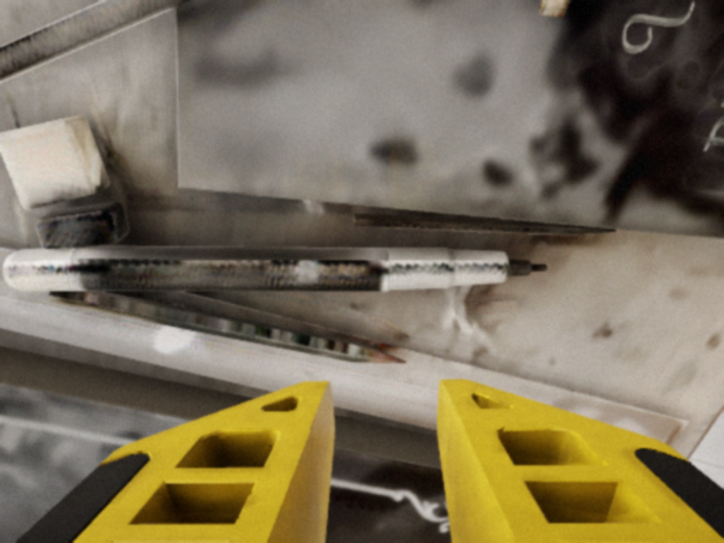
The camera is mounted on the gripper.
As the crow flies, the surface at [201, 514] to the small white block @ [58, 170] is 0.114 metres.
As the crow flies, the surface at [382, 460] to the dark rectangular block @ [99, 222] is 0.116 metres.
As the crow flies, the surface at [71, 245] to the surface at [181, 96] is 0.057 metres.
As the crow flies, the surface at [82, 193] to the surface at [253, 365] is 0.075 metres.
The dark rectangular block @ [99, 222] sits 0.142 metres from the camera.
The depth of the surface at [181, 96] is 0.123 metres.
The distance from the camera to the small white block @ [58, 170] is 0.137 metres.
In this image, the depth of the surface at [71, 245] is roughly 0.145 metres.
